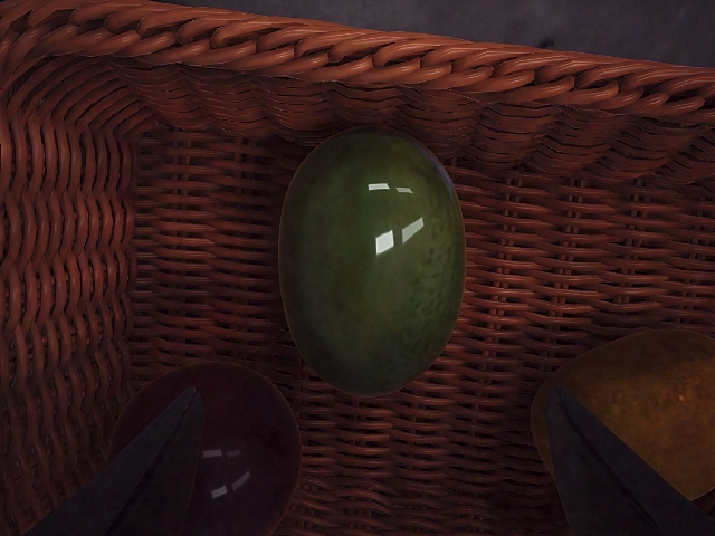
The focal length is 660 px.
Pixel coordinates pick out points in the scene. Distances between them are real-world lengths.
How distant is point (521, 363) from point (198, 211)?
0.129 m

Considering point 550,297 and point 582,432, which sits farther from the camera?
point 550,297

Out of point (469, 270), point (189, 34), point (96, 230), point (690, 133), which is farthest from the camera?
point (469, 270)

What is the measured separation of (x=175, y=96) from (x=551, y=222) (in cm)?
13.1

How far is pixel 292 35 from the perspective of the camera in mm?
167

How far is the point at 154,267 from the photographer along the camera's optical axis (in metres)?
0.238

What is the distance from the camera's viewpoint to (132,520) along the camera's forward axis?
11.5cm

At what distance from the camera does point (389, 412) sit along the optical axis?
0.248 meters

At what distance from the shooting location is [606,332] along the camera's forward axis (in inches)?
9.36

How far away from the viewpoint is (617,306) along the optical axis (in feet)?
0.773

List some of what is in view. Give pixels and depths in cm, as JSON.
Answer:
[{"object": "green fruit", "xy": [369, 231], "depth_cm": 17.7}]

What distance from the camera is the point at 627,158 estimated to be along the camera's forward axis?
0.206 metres

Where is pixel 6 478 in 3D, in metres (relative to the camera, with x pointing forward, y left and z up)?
(0.204, 0.108, -0.065)

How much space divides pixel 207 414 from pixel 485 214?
0.114m

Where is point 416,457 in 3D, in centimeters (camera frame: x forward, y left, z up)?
(25.4, -2.3, -7.3)

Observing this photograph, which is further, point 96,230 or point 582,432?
point 96,230

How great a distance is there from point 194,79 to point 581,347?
162 millimetres

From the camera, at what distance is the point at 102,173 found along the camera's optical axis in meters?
0.213
